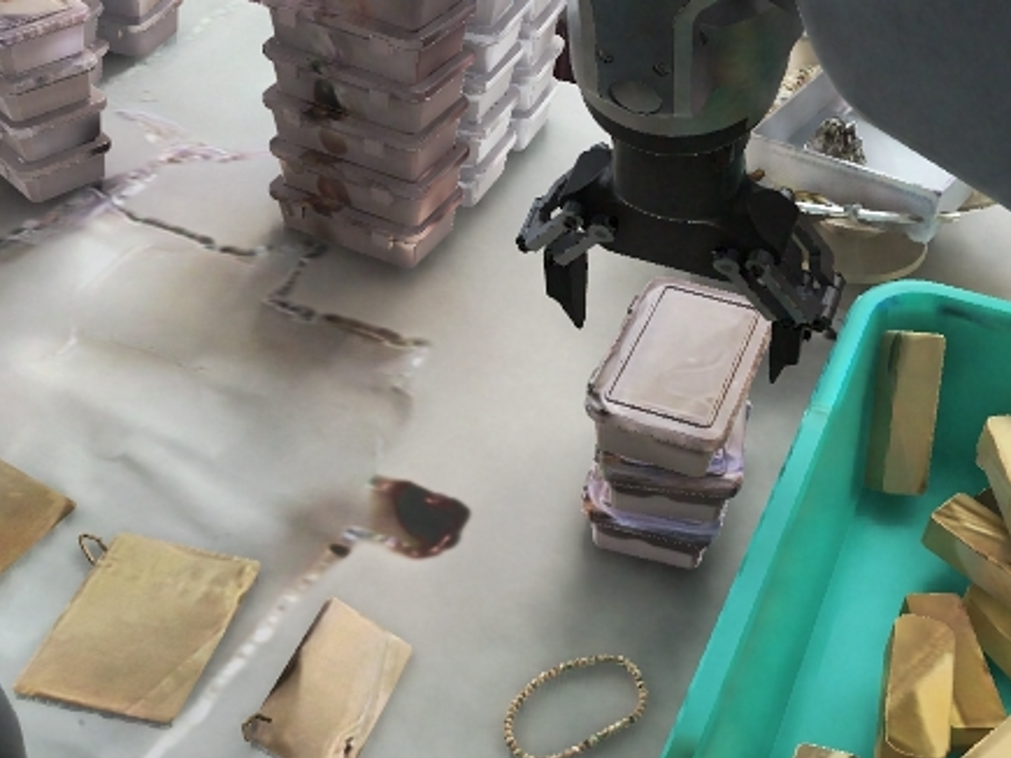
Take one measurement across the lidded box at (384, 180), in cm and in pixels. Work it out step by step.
Actual span ~ 11.0 cm
Opposite edges: (283, 178), (457, 183)
Span in the image = sqrt((457 - 283)**2 + (183 - 178)**2) = 174 px
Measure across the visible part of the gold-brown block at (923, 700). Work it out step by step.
Actual span ~ 2.9 cm
Opposite edges: (881, 697), (952, 703)
Span in the image = sqrt((952 - 881)**2 + (703 - 697)**2) = 71 px
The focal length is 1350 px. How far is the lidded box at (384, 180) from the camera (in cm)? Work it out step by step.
Depth = focal length * actual span / span in the image = 1350 * 11.0 / 174 = 85.3 cm
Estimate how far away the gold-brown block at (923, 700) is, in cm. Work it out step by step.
Depth = focal length * actual span / span in the image = 1350 * 2.9 / 71 = 55.1 cm
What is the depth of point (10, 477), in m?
0.701
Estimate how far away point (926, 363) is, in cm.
68.3
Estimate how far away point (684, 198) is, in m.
0.493
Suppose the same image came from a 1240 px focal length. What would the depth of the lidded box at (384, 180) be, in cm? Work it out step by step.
Depth = focal length * actual span / span in the image = 1240 * 11.0 / 174 = 78.4 cm
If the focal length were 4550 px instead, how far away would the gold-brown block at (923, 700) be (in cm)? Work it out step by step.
Depth = focal length * actual span / span in the image = 4550 * 2.9 / 71 = 185.8 cm
